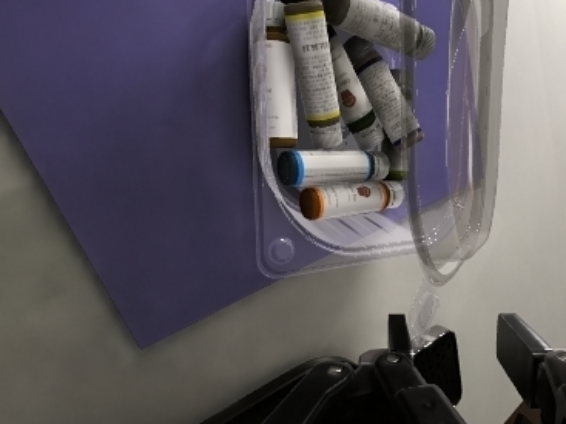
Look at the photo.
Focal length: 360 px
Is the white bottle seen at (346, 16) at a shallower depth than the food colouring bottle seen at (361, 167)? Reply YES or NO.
YES.
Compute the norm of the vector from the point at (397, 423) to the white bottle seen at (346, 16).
20.7 cm.
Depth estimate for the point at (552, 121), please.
39.0 cm.
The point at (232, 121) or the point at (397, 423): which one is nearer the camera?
The point at (397, 423).
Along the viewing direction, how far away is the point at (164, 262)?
22.6 cm.
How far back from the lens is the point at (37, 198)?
20.6 cm.
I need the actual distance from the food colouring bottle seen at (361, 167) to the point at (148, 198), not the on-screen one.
12.8 cm.
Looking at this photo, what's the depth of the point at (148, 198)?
22.1 cm.
